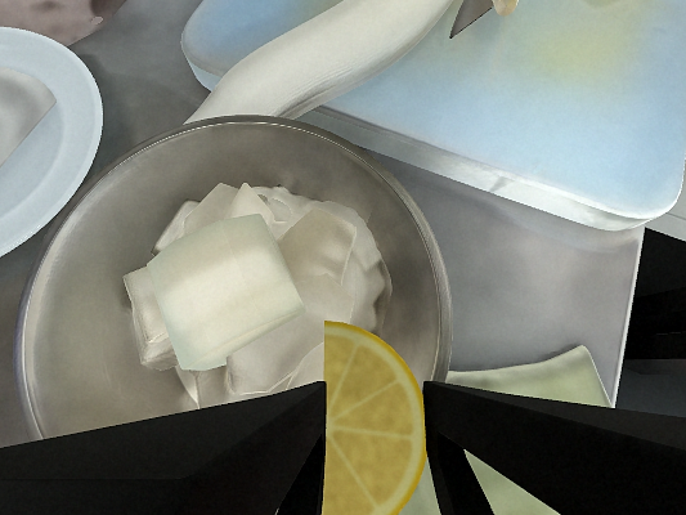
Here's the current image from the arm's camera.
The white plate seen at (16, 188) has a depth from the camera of 229mm.
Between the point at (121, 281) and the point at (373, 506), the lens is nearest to the point at (373, 506).
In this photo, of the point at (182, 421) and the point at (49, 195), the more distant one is the point at (49, 195).
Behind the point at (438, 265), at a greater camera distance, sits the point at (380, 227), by 40mm.
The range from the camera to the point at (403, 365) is 91mm.
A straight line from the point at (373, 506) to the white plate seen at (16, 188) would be 289mm long.
